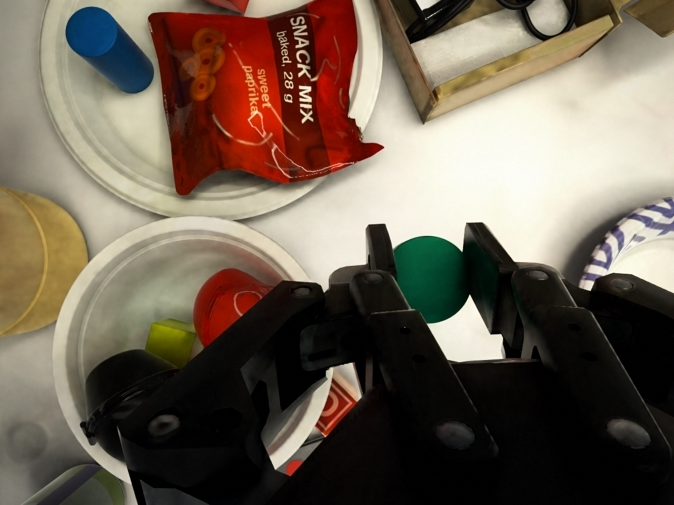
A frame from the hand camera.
Is the blue block at x=129, y=59 more distant from the camera than 50 cm? Yes or no?
no
What's the camera depth reading for the cardboard box at x=519, y=70, in centimeters?
It's about 30.0 cm away.
Between the red chips bag at x=285, y=67 and the point at x=281, y=380, which is nearer the lens?
The point at x=281, y=380 is nearer.
Please give distance of the point at x=194, y=107 from the cardboard box at x=519, y=70. (Unit: centimeters)
Somewhere around 20.0 cm.
